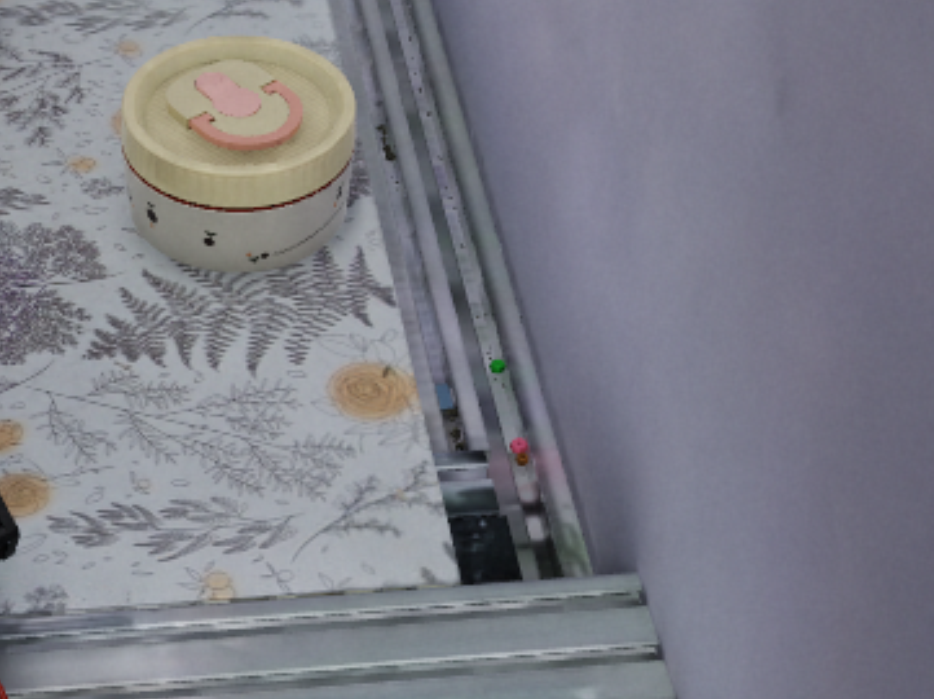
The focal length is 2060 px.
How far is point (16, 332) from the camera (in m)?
1.004
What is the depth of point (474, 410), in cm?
98.3
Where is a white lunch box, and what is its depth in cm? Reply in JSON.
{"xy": [228, 239], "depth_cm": 101.3}
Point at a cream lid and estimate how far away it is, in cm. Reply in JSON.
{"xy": [223, 130], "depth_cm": 100.9}
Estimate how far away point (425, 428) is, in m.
0.957
